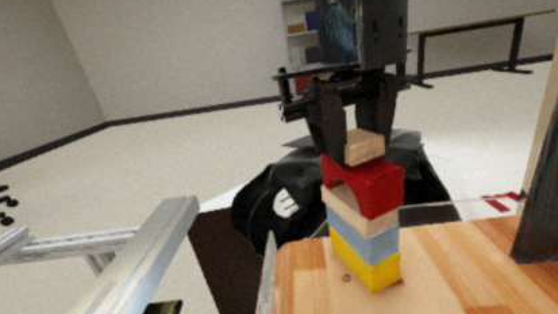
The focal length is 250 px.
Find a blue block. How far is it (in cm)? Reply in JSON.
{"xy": [377, 248], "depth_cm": 17.9}
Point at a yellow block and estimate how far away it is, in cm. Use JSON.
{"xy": [388, 271], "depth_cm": 19.1}
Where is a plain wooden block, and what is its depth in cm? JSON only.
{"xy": [364, 144], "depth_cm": 16.3}
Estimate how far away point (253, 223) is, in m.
0.384
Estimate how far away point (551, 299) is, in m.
0.171
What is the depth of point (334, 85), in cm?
14.0
